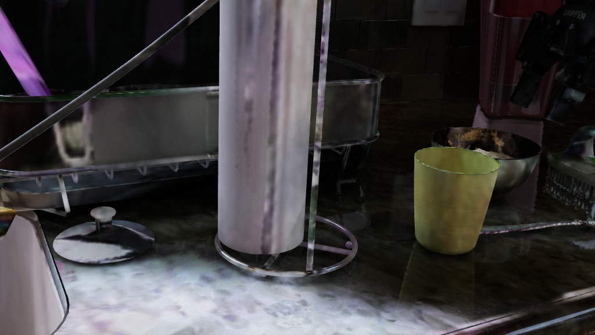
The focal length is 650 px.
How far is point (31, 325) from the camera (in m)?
0.68
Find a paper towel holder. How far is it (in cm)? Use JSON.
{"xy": [278, 100], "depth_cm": 51.6}
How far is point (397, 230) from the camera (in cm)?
64.6
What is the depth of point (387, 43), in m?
1.11
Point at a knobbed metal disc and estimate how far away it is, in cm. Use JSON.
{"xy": [130, 243], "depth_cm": 57.3}
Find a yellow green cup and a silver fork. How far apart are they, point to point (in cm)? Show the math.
Yellow green cup: pixel (449, 186), depth ≈ 56.6 cm
Silver fork: pixel (496, 230), depth ≈ 64.9 cm
Gap in the image plane ≈ 8.1 cm
Depth gap = 64.9 - 56.6 = 8.3 cm
Straight-line distance = √(gap in the image plane² + depth gap²) = √(8.1² + 8.3²) = 11.6 cm
